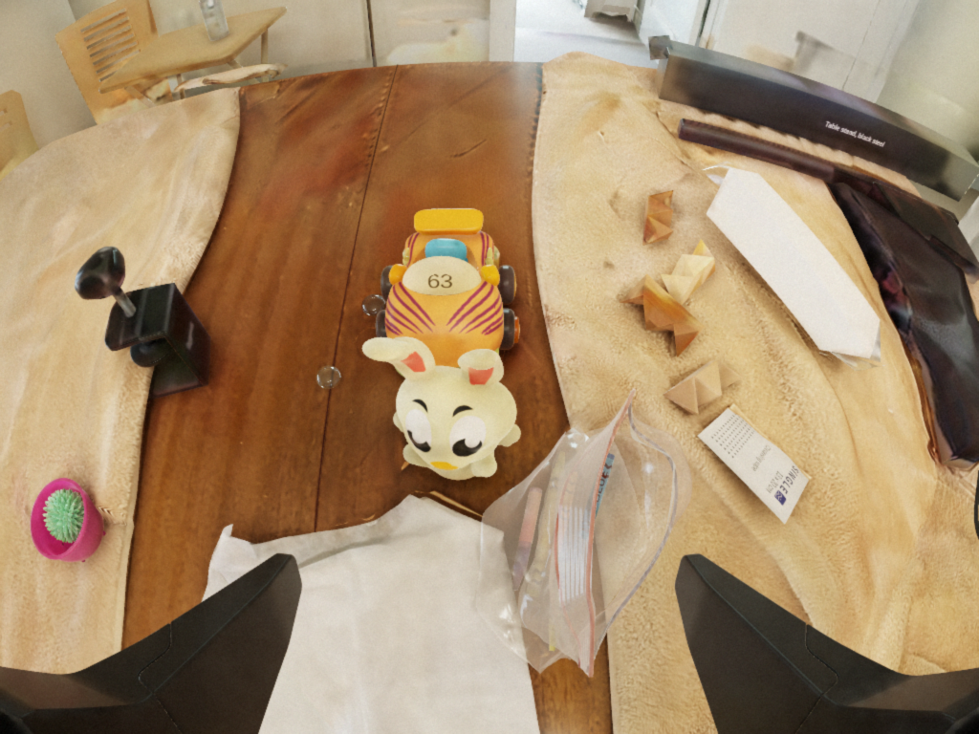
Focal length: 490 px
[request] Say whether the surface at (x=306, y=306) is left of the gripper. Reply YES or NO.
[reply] YES
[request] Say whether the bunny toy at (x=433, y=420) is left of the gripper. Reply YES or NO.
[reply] YES
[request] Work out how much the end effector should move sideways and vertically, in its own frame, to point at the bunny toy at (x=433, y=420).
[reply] left: 25 mm, down: 15 mm
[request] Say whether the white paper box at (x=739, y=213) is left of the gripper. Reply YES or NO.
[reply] NO
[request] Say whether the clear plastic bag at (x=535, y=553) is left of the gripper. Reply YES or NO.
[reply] NO
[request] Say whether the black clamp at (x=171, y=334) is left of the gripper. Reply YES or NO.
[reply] YES
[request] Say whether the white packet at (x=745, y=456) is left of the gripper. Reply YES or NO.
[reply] NO
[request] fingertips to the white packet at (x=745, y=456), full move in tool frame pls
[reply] right: 162 mm, down: 63 mm, forward: 169 mm
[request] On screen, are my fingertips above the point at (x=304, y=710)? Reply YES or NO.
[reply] YES
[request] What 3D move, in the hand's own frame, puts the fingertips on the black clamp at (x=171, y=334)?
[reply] left: 212 mm, up: 12 mm, forward: 194 mm
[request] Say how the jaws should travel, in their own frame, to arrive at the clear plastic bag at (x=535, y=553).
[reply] right: 26 mm, down: 102 mm, forward: 135 mm
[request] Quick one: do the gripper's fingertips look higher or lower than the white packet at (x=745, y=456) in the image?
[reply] lower
